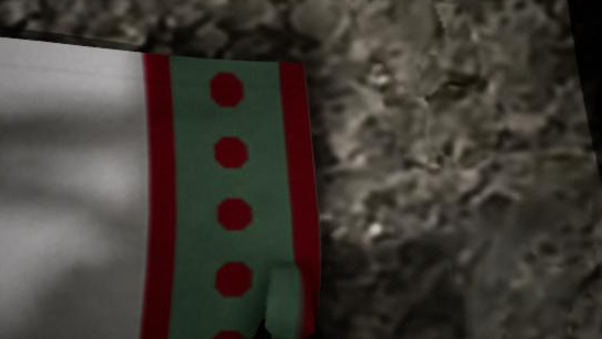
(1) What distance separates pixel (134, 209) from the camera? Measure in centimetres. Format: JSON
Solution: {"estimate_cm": 15.4}
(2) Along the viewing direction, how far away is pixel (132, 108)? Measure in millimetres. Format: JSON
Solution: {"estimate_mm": 159}
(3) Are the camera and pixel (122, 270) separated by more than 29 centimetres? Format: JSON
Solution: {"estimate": false}
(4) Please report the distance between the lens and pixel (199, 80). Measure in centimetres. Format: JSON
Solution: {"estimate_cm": 16.0}
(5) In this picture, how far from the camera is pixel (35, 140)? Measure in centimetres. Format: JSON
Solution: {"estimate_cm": 15.4}
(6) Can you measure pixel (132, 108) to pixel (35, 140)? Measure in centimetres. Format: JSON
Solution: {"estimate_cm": 2.3}
